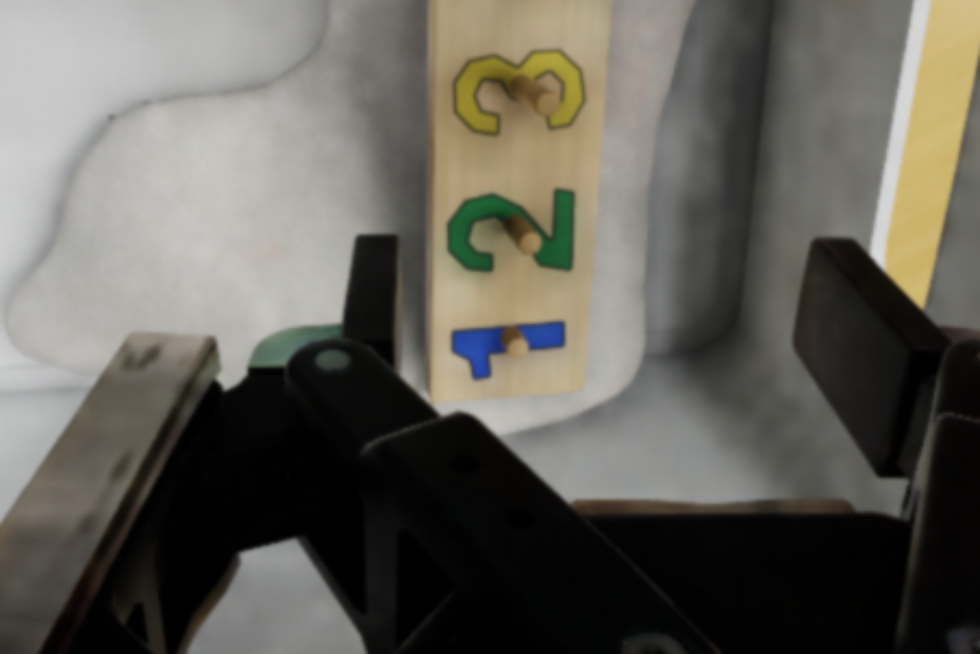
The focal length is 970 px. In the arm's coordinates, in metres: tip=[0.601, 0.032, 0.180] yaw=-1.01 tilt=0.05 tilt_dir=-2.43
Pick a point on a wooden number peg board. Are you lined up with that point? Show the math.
Wooden number peg board: at (500, 183)
Spot straight below the gripper: (527, 52)
Gap right in the picture: about -0.006 m
Gap up in the picture: about -0.040 m
Picture right, in the arm's axes = (cos(yaw), sin(yaw)) = (cos(-1.01), sin(-1.01)) = (0.532, -0.847)
Picture up, in the arm's axes = (-sin(yaw), cos(yaw)) = (0.847, 0.532)
Move = gap right * picture right + gap up * picture up = -0.006 * (0.532, -0.847) + (-0.040) * (0.847, 0.532) = (-0.037, -0.016) m
Goal = tip + move = (0.601, 0.032) + (-0.037, -0.016) = (0.564, 0.016) m
Length of the move = sqrt((-0.037)^2 + (-0.016)^2) = 0.040 m
Lined up (within 0.02 m)? 0.040 >= 0.02, so no
